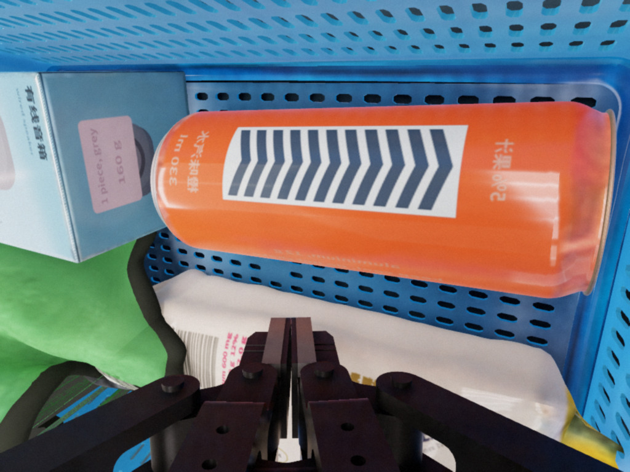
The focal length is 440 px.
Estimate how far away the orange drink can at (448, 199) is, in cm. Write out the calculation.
Physical span ≈ 14.2 cm
Edges: (152, 199), (612, 199)
Span in pixels = 612 − 152 = 460 px
Depth = focal length × physical span ÷ span in pixels = 440 × 14.2 ÷ 460 = 13.6 cm
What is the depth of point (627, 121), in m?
0.141
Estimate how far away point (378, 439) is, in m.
0.077
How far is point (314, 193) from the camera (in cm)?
13.4
